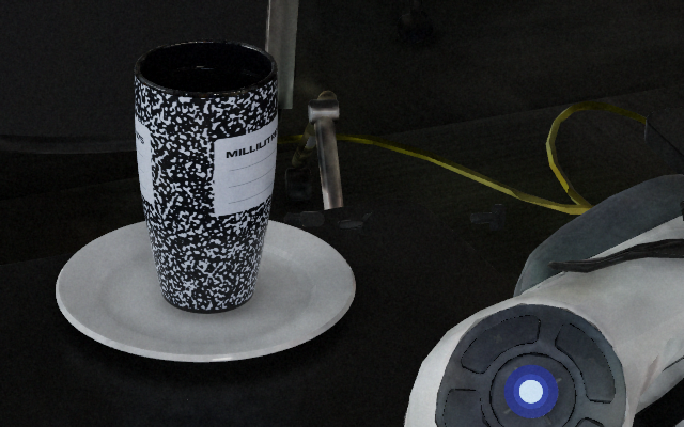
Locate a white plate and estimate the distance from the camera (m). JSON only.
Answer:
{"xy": [111, 296], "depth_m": 1.320}

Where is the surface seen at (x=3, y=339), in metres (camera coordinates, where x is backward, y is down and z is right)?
(-1.274, 0.078, -0.208)

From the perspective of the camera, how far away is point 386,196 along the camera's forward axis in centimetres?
303.4

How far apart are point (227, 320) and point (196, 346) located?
0.05 meters

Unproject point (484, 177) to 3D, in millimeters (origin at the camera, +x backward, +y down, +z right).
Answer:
(-3070, -53, 212)

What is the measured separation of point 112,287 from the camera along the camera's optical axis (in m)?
1.33

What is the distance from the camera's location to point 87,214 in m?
2.97

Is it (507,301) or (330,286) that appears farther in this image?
(330,286)

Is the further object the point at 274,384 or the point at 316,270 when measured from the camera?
the point at 316,270

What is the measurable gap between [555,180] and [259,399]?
6.288 ft

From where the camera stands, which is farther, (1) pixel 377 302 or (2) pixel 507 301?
(1) pixel 377 302

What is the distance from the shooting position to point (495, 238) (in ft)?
9.59

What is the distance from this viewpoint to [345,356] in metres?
1.26

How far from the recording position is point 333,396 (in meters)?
1.22

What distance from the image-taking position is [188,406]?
1.21 m

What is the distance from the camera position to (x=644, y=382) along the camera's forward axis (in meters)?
0.78

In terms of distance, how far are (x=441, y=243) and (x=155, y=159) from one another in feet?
0.79

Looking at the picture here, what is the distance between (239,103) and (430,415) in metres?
0.47
